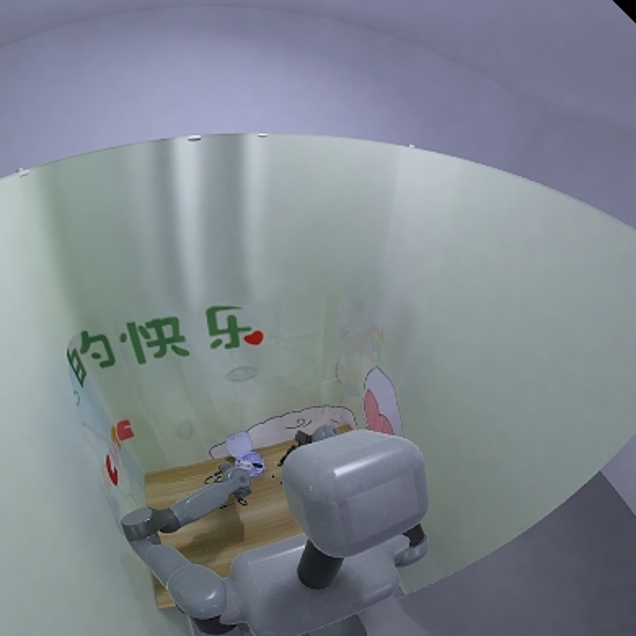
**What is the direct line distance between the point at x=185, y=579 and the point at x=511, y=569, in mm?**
2172

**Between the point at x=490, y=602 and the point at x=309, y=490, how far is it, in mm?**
2124

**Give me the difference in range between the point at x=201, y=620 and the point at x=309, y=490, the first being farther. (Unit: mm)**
72

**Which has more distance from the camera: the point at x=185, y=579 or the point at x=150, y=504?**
point at x=150, y=504

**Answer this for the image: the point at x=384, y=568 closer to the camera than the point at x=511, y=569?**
Yes

